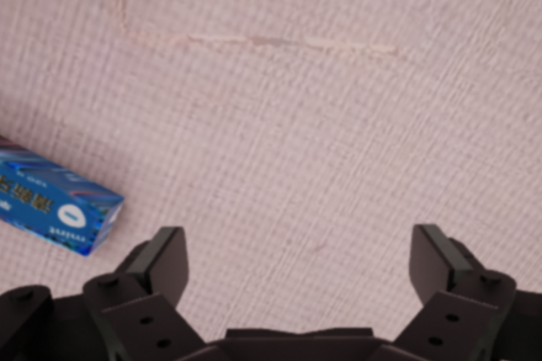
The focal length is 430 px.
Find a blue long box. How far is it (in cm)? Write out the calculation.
Pixel: (15, 186)
Endpoints: (19, 229), (52, 162)
Apparent size = sqrt((52 - 19)^2 + (229 - 162)^2) = 75 px
Physical size: about 6.3 cm
Depth = focal length * physical size / apparent size = 430 * 6.3 / 75 = 36.1 cm
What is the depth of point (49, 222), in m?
0.360
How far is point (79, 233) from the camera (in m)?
0.362
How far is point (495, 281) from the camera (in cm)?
10.5
